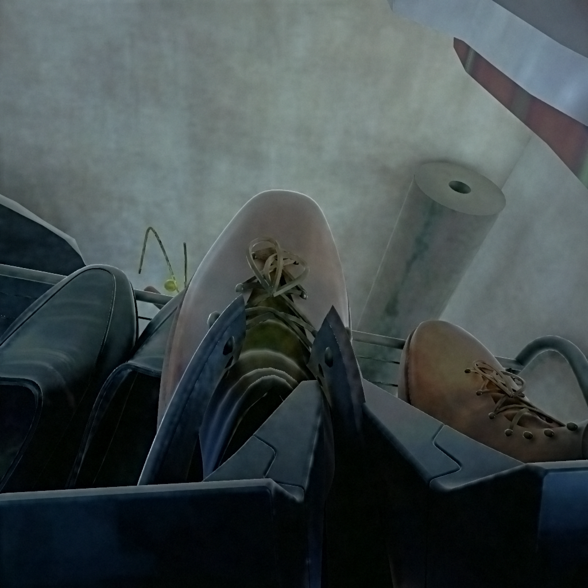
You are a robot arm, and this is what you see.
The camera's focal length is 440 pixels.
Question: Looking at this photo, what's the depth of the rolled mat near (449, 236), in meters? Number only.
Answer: 0.536

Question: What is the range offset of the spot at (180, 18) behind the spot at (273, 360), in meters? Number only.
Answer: 0.357

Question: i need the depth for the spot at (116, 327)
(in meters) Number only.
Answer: 0.375

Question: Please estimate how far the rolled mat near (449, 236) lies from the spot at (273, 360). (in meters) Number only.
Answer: 0.442

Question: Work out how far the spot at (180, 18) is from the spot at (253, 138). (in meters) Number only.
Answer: 0.159

